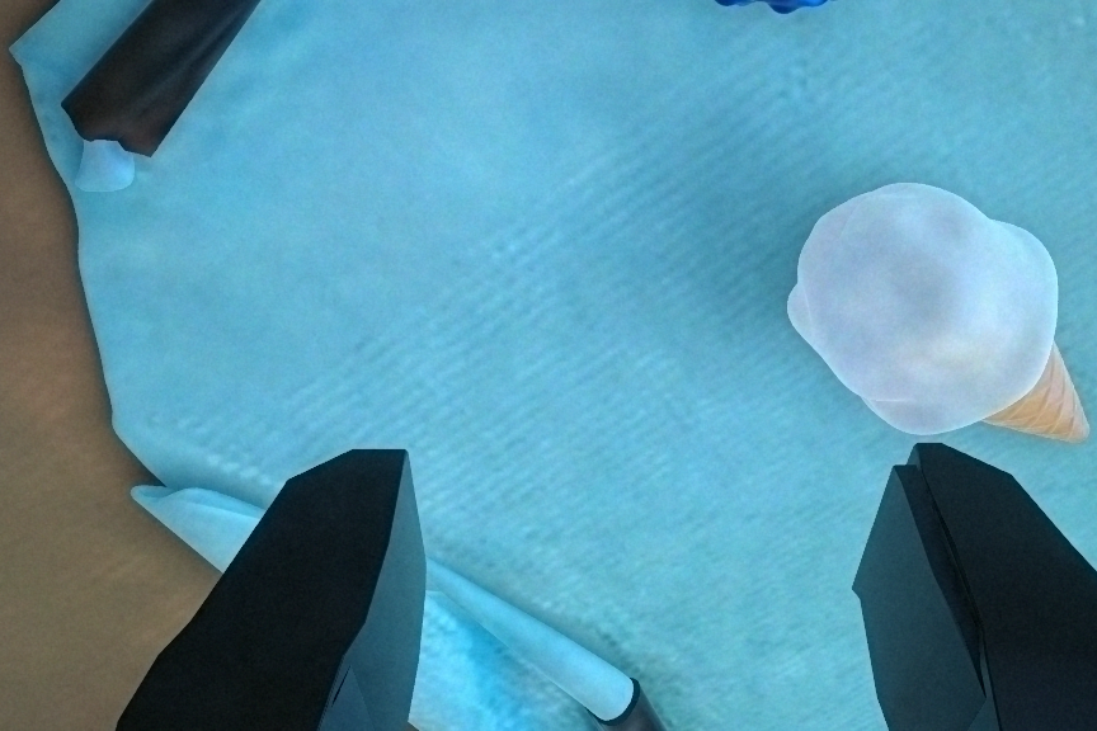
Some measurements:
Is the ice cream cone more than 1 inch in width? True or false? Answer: True
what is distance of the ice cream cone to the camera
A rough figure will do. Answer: About 6 inches from the camera.
